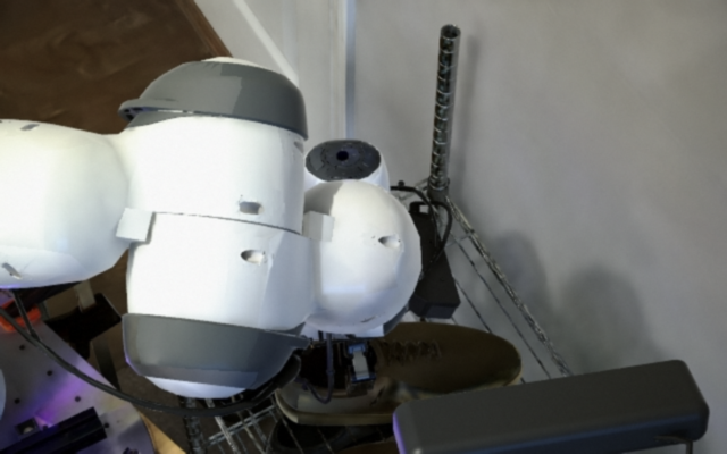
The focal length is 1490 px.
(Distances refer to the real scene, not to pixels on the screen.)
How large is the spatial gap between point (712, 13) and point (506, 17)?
382mm

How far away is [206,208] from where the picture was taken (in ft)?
2.982

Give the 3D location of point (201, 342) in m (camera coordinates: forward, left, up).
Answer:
(0.904, 0.099, -0.070)

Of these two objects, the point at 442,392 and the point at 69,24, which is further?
the point at 69,24

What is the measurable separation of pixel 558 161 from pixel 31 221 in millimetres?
852

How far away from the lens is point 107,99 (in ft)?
8.792

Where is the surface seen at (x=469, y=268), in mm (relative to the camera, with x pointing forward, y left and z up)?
(2031, -145, -57)

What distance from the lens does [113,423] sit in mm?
1398

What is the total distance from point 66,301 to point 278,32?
1.877 ft

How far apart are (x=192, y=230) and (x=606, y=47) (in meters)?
0.633

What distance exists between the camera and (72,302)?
2.461m

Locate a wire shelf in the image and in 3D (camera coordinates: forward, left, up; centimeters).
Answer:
(449,49), at (163.3, -9.4, 19.5)

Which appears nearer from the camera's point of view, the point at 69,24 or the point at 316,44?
the point at 316,44

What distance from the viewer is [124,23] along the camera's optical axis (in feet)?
9.095

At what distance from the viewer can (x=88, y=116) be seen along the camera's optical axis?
2.660 meters

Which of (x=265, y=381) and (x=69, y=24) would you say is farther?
(x=69, y=24)

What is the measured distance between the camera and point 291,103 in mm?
944

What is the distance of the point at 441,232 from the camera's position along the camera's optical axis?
77.75 inches
